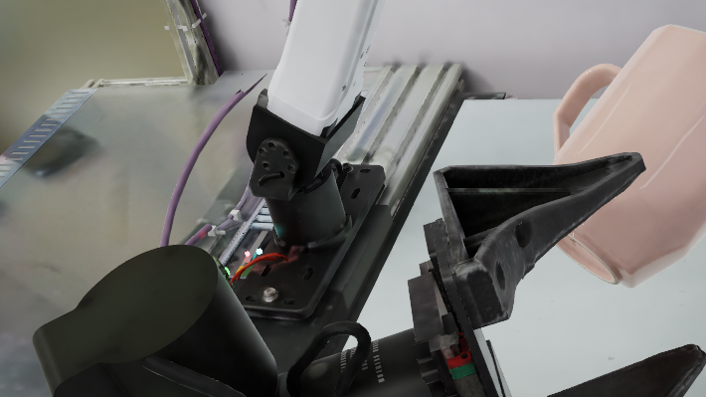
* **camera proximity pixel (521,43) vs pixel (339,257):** Pixel (339,257).
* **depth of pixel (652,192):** 47 centimetres.
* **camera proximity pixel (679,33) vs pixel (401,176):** Pixel (679,33).
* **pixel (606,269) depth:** 51 centimetres.
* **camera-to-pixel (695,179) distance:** 47 centimetres.
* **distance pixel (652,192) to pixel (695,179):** 2 centimetres.
